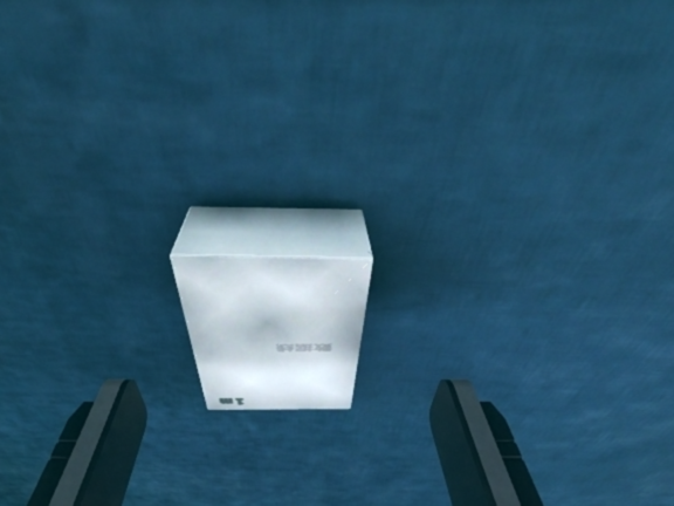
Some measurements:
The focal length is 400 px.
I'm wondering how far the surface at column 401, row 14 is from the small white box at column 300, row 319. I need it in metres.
0.084 m
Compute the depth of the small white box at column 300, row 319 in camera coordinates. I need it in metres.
0.121 m
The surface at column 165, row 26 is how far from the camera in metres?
0.093 m
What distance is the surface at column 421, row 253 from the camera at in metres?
0.143 m
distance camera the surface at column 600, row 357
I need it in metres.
0.185 m
